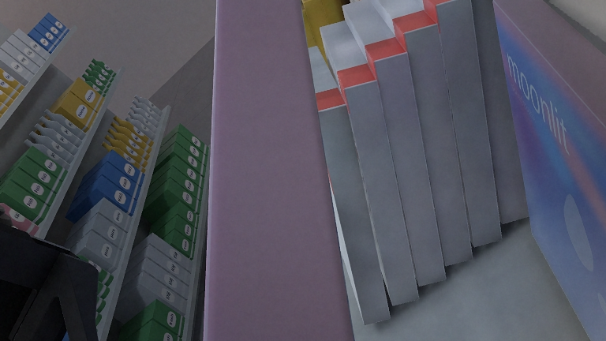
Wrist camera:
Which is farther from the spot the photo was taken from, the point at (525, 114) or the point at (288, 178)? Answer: the point at (525, 114)
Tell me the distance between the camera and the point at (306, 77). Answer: 11.4 centimetres
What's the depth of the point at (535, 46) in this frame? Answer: 24.8 centimetres
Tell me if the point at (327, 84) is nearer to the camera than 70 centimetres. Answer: yep
